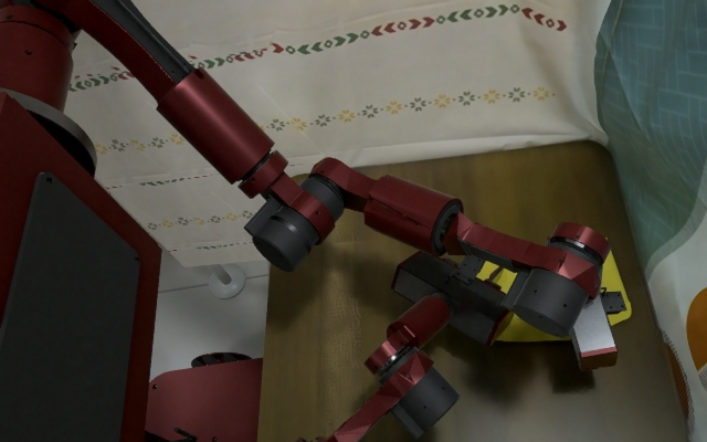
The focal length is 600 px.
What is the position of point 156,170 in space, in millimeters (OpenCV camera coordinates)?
(-375, -96, 1146)

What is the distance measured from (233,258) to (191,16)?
74.5 cm

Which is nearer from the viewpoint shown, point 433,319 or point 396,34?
point 433,319

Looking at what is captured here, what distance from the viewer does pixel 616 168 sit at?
3.353 ft

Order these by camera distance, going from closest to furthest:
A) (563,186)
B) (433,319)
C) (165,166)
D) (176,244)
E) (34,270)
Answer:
(34,270)
(433,319)
(563,186)
(165,166)
(176,244)

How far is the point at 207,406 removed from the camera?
1373 mm

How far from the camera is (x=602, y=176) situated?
1016mm

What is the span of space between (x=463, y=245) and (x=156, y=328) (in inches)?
57.17

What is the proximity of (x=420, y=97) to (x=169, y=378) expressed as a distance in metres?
0.900

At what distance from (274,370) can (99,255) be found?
0.450 m

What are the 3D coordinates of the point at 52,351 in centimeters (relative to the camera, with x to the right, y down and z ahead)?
(-23.7, 10.3, 47.5)

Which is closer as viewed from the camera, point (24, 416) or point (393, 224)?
point (24, 416)

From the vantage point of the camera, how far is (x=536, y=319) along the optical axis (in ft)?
1.944

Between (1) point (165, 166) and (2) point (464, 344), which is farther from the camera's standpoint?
(1) point (165, 166)

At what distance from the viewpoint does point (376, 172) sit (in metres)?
1.107

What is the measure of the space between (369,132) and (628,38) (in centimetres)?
44.1

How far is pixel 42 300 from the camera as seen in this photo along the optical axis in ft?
1.555

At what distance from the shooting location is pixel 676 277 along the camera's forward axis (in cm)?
79.1

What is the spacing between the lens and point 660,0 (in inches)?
25.94

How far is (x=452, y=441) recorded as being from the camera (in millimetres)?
850

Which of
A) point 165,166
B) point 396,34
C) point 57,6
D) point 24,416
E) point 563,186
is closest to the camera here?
point 24,416

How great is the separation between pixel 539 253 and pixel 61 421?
45.4 cm

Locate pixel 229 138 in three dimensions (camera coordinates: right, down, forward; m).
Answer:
(-0.141, -0.094, 0.685)
